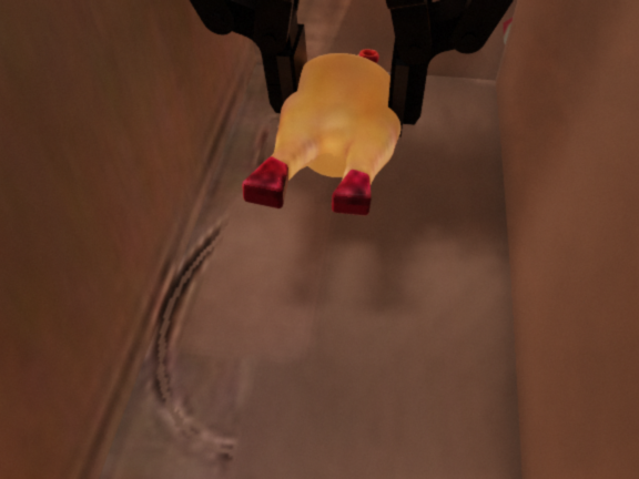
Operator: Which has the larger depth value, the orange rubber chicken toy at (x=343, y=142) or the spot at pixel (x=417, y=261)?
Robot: the spot at pixel (x=417, y=261)
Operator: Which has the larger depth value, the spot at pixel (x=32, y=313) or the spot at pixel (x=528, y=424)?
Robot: the spot at pixel (x=528, y=424)
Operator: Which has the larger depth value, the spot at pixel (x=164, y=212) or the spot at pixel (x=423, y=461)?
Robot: the spot at pixel (x=164, y=212)
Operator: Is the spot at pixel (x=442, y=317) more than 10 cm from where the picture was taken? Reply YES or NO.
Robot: YES
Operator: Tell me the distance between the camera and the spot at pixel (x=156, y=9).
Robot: 19.8 cm
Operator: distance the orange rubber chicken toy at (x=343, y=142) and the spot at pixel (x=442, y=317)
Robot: 8.6 cm
